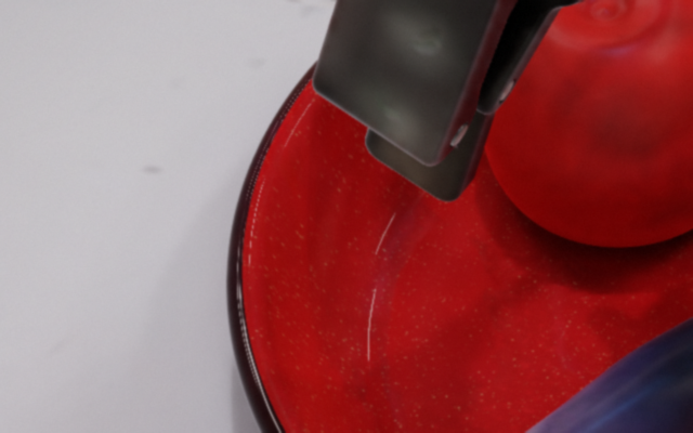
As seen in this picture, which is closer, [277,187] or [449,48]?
[449,48]

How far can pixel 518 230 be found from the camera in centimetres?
67.1

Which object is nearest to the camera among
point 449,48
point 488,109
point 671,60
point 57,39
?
point 449,48

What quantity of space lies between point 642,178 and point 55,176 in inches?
6.56

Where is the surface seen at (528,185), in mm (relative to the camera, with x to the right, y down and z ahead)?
(45, -8, 644)

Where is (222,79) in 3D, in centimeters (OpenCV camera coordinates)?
(-3.4, -3.8, 72.0)

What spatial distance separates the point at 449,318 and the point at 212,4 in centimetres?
13.8

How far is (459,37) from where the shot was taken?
0.434 metres

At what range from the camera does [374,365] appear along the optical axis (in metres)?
0.645

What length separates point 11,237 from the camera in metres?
0.687

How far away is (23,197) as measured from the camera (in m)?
0.696

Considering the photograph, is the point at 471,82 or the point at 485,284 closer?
the point at 471,82

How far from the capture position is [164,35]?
0.734m

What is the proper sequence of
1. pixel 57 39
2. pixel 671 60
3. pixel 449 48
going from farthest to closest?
1. pixel 57 39
2. pixel 671 60
3. pixel 449 48

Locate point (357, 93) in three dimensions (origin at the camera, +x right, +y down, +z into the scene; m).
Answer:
(0.002, -0.022, 0.457)

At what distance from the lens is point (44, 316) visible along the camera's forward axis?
669mm

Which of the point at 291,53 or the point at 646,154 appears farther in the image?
the point at 291,53

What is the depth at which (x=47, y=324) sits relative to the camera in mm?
667

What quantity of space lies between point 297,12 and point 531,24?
0.274 metres

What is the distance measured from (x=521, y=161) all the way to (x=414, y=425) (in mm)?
70

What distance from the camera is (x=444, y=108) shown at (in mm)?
447

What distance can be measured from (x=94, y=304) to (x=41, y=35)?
103 millimetres

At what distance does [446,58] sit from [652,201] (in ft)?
0.675
